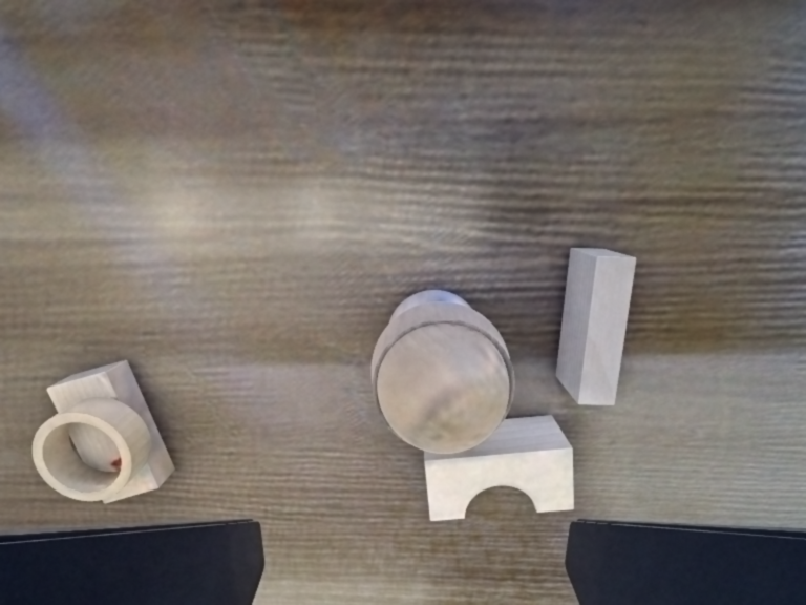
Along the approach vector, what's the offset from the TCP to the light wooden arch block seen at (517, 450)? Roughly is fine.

About 9 cm.

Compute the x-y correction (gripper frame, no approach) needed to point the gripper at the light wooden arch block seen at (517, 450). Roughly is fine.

5 cm right / 4 cm down.

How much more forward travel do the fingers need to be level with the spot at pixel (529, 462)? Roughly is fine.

About 8 cm.

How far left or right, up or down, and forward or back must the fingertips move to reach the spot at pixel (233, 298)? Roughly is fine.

8 cm left / 1 cm up / 12 cm forward.

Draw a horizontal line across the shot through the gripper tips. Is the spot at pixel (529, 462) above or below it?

Above.

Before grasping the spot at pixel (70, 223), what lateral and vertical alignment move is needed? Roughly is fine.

15 cm left / 5 cm up.

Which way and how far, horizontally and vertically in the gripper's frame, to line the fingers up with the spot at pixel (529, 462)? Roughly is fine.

5 cm right / 5 cm down.

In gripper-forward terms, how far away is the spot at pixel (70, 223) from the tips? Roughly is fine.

About 12 cm.

